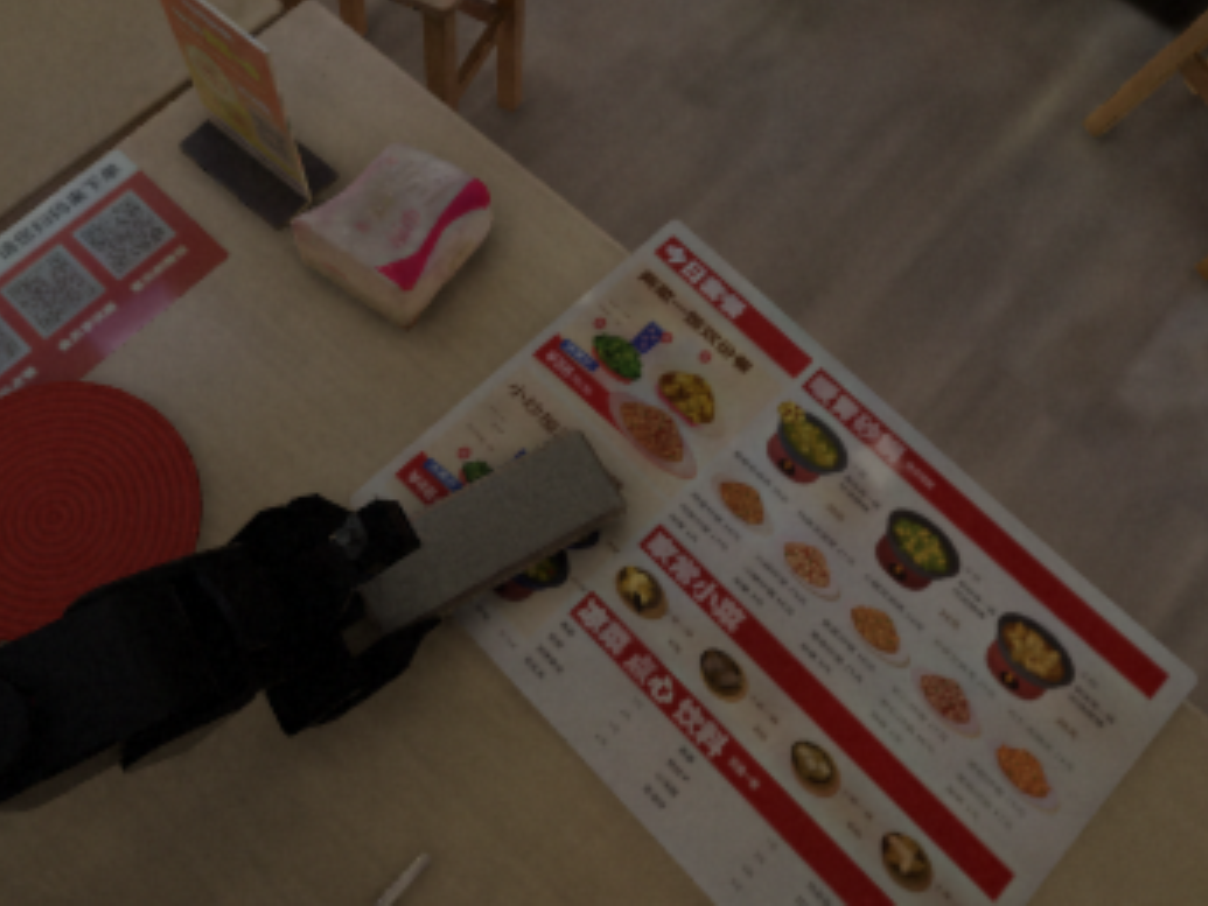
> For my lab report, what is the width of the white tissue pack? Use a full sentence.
To grasp the white tissue pack, the gripper must open about 3.5 inches.
